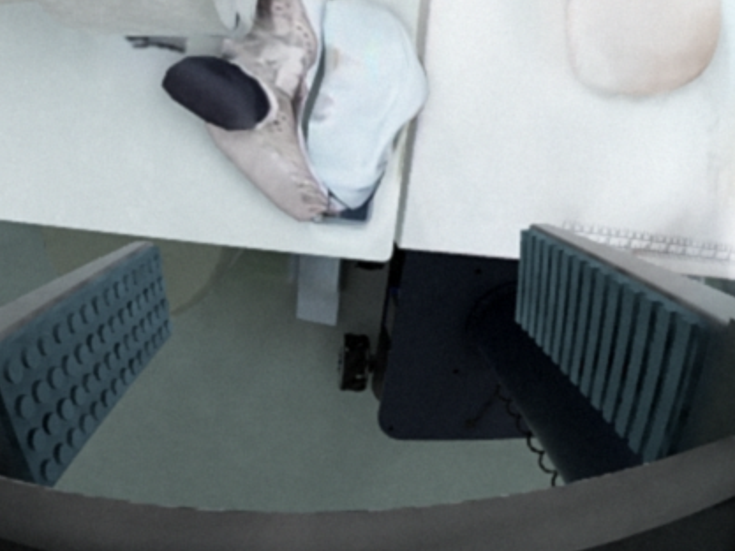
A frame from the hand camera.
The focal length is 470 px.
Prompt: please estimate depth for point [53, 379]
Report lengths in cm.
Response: 5.3 centimetres.

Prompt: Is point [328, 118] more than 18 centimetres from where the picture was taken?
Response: Yes.

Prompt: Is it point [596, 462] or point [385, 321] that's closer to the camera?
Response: Point [596, 462].

